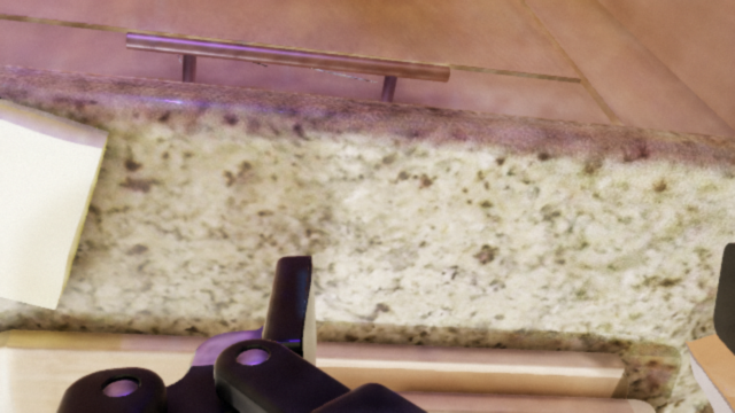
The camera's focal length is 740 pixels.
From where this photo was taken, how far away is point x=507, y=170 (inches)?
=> It's 16.8 inches away.
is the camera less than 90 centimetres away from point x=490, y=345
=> Yep
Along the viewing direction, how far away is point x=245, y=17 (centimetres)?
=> It's 57.4 centimetres away.
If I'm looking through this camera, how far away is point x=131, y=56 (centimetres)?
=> The camera is 49.1 centimetres from point x=131, y=56.
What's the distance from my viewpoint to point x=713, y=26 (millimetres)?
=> Around 583 millimetres.
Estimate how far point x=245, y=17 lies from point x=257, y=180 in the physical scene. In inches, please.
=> Straight line: 8.3 inches.
